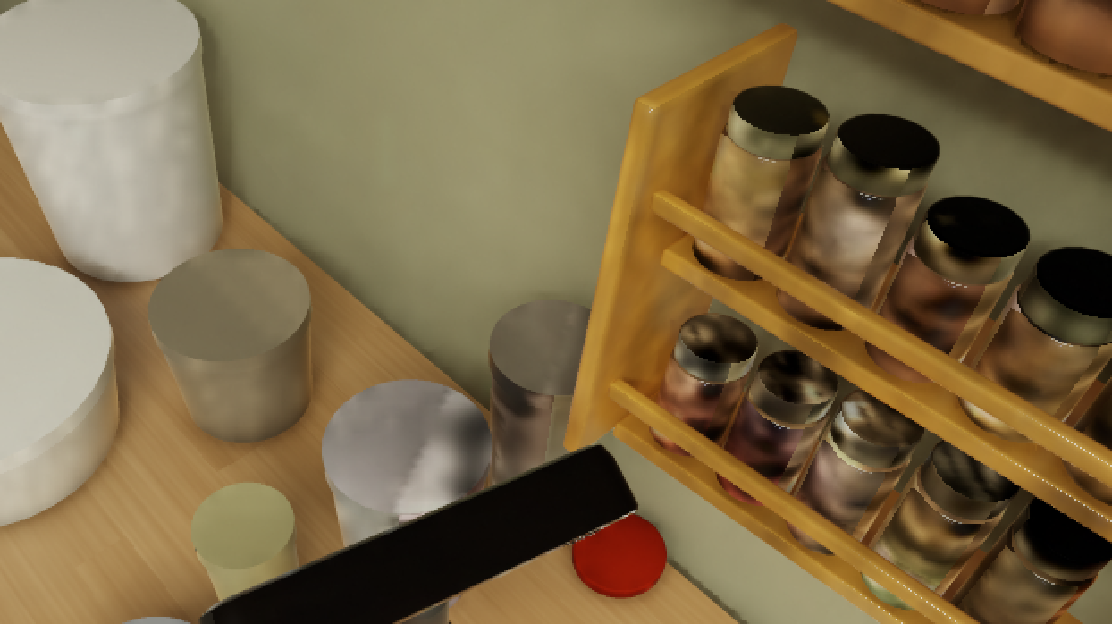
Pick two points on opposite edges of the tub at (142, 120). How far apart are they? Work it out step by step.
Physical size ~ 17.2 cm
Edges: (25, 172), (205, 85)
Size in pixels = sqrt((205 - 25)**2 + (172 - 85)**2) = 200 px
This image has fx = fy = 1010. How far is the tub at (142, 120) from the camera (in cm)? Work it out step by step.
Depth = focal length * physical size / size in pixels = 1010 * 17.2 / 200 = 86.9 cm
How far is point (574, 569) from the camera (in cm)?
76.2
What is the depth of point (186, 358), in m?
0.745
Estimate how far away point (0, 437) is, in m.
0.718
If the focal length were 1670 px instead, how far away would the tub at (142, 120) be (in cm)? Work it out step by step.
Depth = focal length * physical size / size in pixels = 1670 * 17.2 / 200 = 143.6 cm
